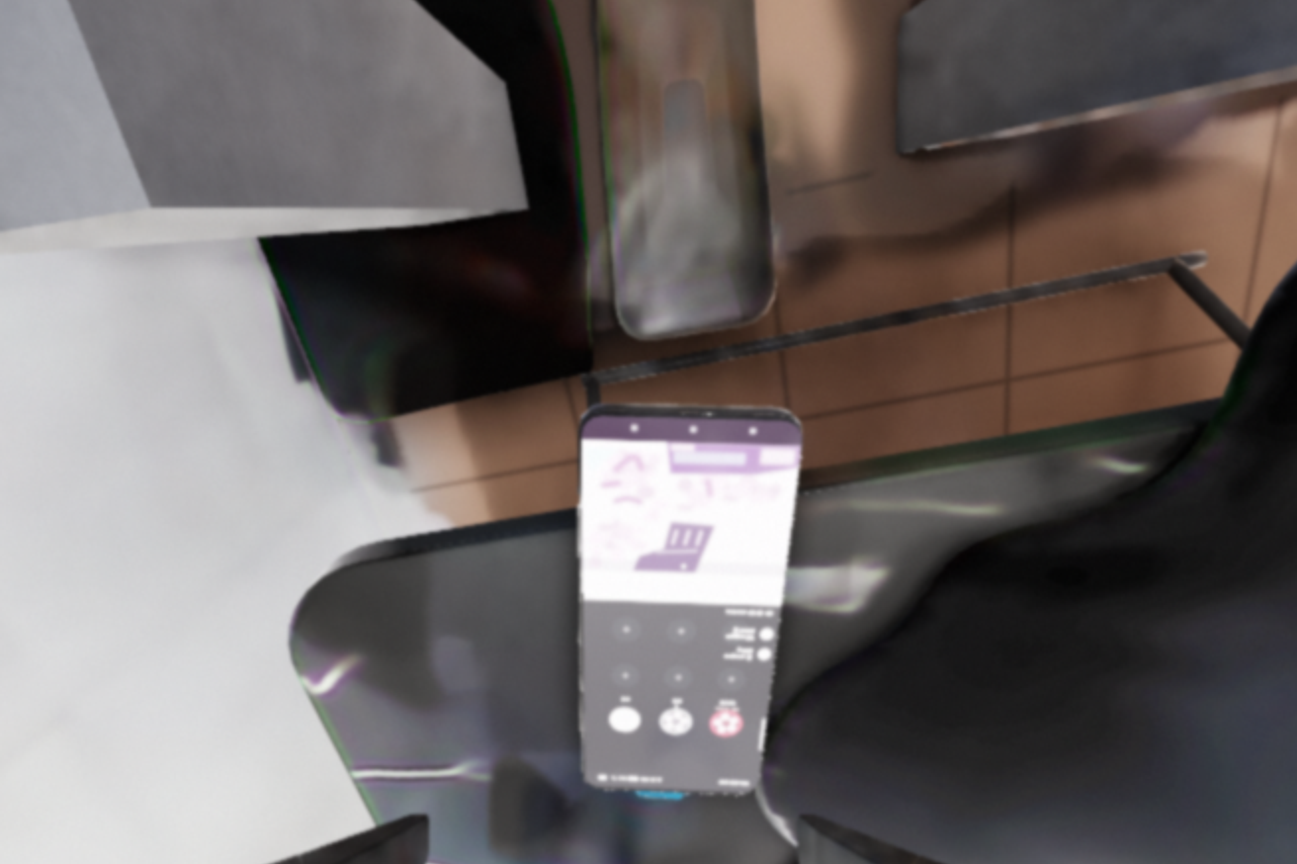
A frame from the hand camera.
Give me the width of the black smartphone, please. Measure in inches. A rough figure will do. 3 in
What depth would a depth sensor at the camera report for the black smartphone in inches? A rough figure will do. 9 in
The grey rounded slab is how far from the camera in inches? A rough figure will do. 27 in
